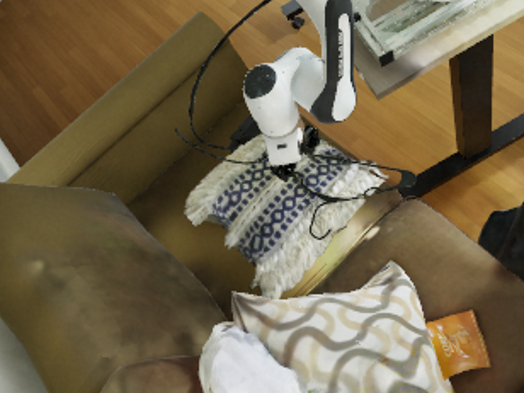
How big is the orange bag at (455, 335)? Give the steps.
Physical size ≈ 13.1 cm
Edges: (449, 316), (467, 370)
Size in pixels = √((467 - 449)² + (370 - 316)²) = 57 px
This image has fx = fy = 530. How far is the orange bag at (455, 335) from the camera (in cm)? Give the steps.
Depth = focal length · physical size / size in pixels = 530 · 13.1 / 57 = 121.8 cm
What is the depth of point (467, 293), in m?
1.32
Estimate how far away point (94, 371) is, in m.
1.10
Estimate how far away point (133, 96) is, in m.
1.64
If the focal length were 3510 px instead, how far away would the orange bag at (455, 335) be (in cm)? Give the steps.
Depth = focal length · physical size / size in pixels = 3510 · 13.1 / 57 = 806.7 cm
